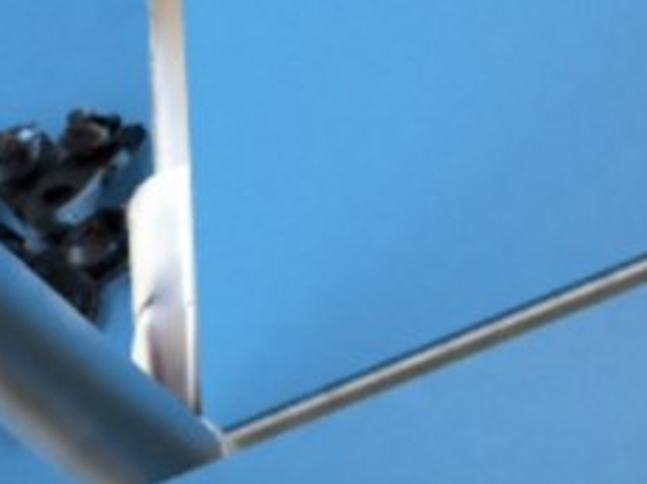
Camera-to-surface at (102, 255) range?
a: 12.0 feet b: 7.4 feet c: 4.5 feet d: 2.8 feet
c
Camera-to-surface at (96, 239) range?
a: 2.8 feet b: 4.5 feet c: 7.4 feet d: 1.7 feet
b
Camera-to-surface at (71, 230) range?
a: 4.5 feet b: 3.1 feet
a
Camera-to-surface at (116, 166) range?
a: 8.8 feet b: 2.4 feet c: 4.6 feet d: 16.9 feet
c
